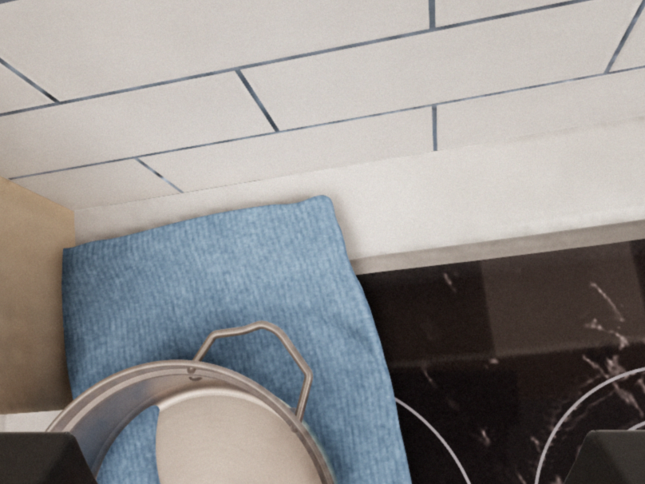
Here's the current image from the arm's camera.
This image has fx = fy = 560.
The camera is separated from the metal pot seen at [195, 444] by 0.19 m.
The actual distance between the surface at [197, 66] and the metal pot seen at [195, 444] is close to 0.12 m.
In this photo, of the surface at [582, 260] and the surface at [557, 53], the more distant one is the surface at [582, 260].
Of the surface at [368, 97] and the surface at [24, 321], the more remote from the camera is the surface at [24, 321].
